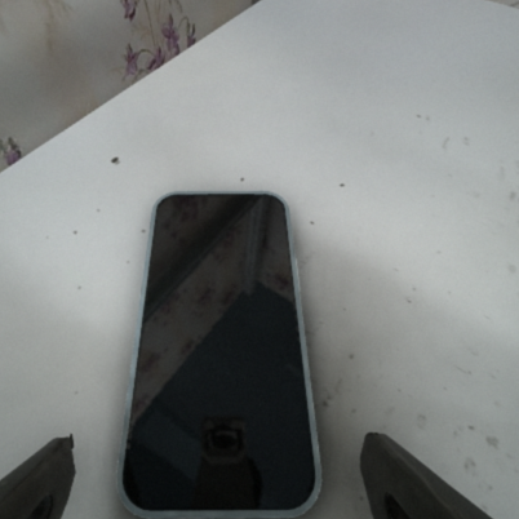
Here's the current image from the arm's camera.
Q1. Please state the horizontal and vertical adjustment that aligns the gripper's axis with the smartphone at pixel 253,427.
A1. right: 14 mm and down: 13 mm

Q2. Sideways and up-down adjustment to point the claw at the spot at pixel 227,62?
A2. right: 6 mm and up: 146 mm

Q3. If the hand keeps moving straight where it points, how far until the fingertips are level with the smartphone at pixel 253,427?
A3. 16 mm

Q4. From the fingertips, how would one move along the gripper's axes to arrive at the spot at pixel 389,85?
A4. right: 129 mm, up: 127 mm and forward: 208 mm

